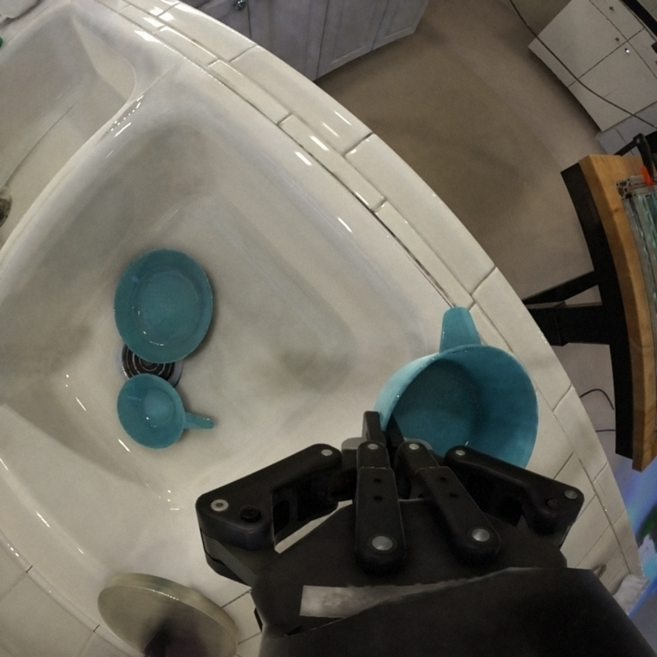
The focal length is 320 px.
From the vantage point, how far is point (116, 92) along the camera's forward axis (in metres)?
0.348

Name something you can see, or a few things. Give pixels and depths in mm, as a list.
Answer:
- base cabinet door (346, 35): 872 mm
- small teal container (144, 396): 389 mm
- oval teal dish (175, 324): 396 mm
- round lid (192, 622): 197 mm

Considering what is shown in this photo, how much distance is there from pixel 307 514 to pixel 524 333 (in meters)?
0.248

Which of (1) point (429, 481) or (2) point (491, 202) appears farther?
(2) point (491, 202)

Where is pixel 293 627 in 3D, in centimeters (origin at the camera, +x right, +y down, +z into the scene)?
(-0.7, 5.7, 4.2)

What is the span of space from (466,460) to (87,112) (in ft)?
2.309

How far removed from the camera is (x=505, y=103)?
1269mm

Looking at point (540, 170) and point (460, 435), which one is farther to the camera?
point (540, 170)

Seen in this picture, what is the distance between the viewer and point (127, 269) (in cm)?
36.0

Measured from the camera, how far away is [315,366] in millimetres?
417

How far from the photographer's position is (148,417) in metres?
0.390

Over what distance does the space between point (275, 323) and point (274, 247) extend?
3.88 inches

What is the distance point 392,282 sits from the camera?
24.1 centimetres

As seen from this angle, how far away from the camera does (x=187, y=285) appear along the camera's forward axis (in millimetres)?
397

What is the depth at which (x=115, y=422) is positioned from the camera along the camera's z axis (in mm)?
383

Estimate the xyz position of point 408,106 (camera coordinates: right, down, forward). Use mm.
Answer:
(367, -1021, 1197)

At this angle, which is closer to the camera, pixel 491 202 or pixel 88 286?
pixel 88 286

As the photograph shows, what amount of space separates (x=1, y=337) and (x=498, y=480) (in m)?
0.485
